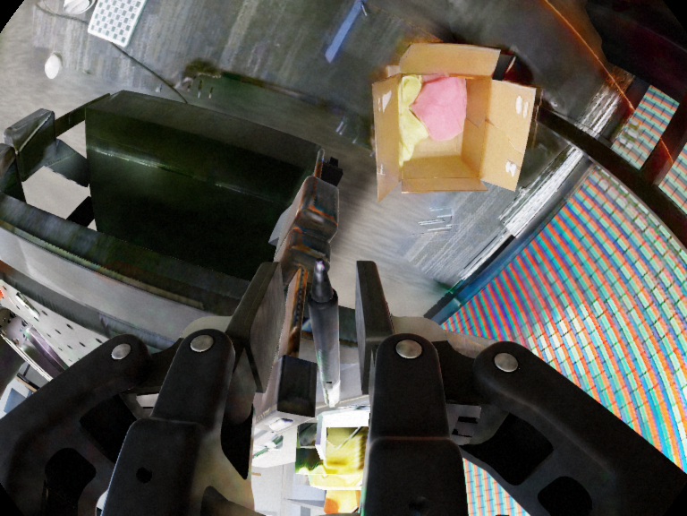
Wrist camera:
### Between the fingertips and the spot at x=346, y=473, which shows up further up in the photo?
the fingertips

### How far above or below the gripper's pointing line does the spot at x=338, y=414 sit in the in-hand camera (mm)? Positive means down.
150

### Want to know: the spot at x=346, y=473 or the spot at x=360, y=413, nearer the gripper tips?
spot at x=360, y=413

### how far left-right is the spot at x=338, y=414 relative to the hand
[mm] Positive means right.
4

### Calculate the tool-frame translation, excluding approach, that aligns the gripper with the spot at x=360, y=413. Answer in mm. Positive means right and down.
[21, 148]

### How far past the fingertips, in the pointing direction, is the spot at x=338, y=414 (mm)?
48

